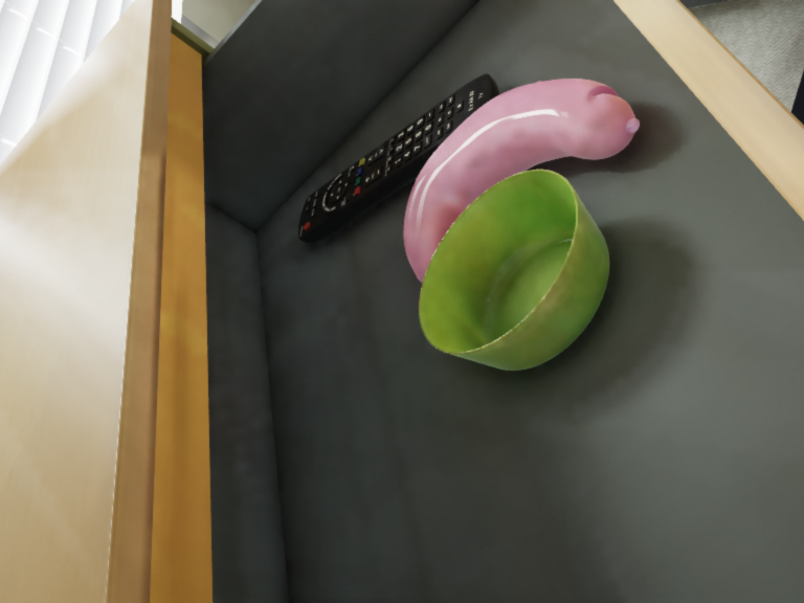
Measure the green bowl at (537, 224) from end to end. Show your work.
True size ≈ 11.8 cm
Endpoints: (443, 351), (586, 208)
Apparent size = √((586 - 443)² + (351 - 208)²) = 202 px
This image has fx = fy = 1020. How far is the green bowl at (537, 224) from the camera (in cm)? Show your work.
Distance from the camera = focal length × true size / apparent size = 1020 × 11.8 / 202 = 59.6 cm
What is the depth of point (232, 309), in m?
0.831
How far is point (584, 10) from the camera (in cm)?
73.6
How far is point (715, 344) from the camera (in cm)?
49.4
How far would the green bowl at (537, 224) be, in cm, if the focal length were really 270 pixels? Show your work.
Distance from the camera = focal length × true size / apparent size = 270 × 11.8 / 202 = 15.8 cm
